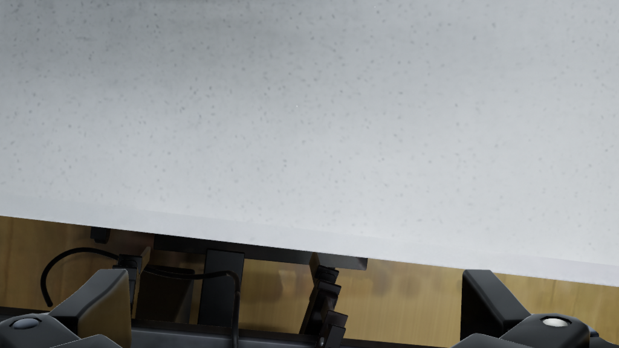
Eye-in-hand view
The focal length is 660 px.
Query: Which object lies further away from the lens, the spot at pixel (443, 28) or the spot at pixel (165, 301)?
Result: the spot at pixel (165, 301)
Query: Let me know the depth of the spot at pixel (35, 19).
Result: about 55.0 cm
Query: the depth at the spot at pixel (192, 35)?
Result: about 56.1 cm
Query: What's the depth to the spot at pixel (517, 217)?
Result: about 59.8 cm
